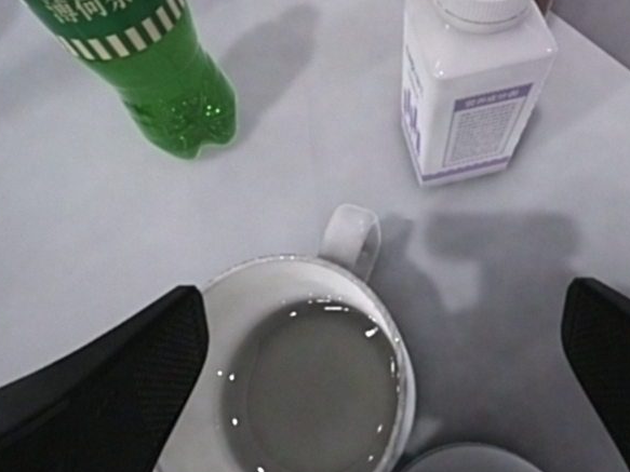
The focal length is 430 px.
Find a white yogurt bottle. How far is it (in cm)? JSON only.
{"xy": [470, 48], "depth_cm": 17.2}
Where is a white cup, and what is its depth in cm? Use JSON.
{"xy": [289, 356], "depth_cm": 19.6}
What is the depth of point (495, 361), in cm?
21.3
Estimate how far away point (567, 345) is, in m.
0.116
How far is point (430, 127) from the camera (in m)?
0.203
